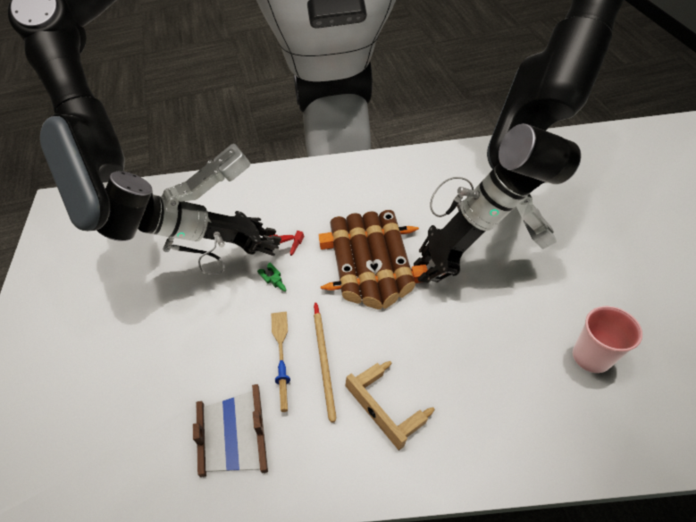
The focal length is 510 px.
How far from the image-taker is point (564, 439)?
0.701 metres

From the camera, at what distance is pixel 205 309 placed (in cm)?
83.9

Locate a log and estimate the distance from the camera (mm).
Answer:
(333,239), 899 mm

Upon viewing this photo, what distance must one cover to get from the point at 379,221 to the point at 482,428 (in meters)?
0.387

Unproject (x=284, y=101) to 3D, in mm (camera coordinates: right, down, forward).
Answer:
(-310, -770, 2446)

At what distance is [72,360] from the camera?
30.92 inches

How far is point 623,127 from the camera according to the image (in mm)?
1084

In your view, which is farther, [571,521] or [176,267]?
[571,521]

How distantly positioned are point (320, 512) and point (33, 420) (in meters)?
0.451

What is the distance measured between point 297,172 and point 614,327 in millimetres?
622

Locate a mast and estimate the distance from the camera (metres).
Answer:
[325, 380], 0.745 metres

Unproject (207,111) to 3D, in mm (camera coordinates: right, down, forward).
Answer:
(-683, -726, 2424)

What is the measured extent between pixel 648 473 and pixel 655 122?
732mm

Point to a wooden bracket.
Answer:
[419, 416]

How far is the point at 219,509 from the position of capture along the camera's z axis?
0.650 meters

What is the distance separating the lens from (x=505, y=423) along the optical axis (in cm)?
71.6

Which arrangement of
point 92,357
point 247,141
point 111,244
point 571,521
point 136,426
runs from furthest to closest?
1. point 247,141
2. point 571,521
3. point 111,244
4. point 92,357
5. point 136,426

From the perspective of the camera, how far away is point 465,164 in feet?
3.390

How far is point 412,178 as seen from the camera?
3.331 feet

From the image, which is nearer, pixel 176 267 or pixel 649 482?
pixel 649 482

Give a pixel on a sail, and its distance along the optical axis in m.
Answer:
(232,424), 0.715 m

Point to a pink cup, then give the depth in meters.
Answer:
[590,351], 0.722 meters
